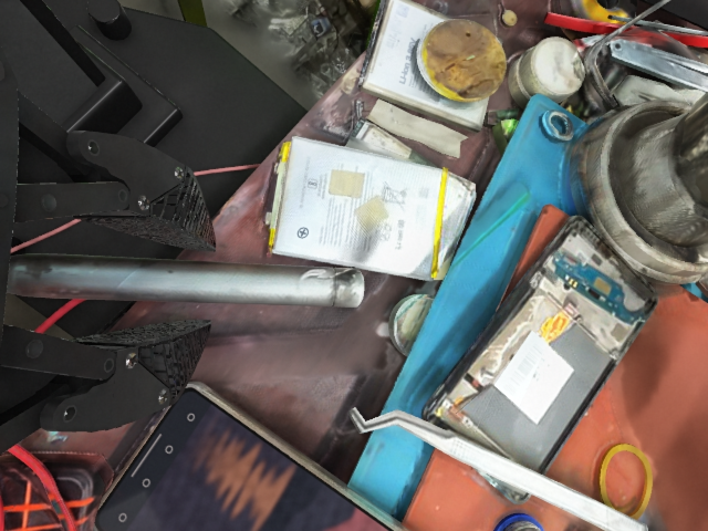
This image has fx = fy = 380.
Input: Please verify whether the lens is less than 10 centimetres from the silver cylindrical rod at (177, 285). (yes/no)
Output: no
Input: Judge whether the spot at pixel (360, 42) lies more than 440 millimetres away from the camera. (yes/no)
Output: yes
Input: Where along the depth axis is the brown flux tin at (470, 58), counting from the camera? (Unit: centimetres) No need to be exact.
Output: The camera is 23 centimetres from the brown flux tin at (470, 58).
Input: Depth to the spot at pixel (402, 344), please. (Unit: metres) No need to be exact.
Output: The spot at pixel (402, 344) sits about 0.22 metres away.
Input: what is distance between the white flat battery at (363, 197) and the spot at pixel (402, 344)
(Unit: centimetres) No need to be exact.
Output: I'd say 9 centimetres.
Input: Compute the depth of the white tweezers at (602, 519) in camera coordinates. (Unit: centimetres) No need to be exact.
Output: 19 centimetres, roughly.
